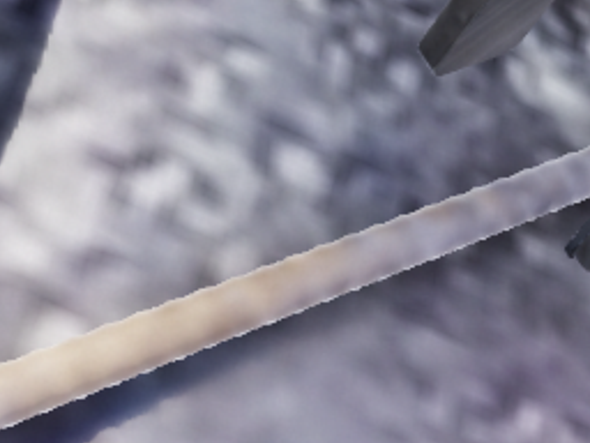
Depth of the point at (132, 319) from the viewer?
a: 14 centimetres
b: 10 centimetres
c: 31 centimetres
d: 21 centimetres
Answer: c
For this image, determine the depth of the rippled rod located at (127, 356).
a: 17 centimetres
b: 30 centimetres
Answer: b
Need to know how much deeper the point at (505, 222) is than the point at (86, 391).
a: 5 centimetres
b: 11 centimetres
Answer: a
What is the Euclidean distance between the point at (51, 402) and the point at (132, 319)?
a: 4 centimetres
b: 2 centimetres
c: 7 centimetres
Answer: b
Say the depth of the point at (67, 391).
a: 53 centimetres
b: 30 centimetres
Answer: b
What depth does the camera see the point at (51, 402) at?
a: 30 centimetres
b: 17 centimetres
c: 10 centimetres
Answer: a
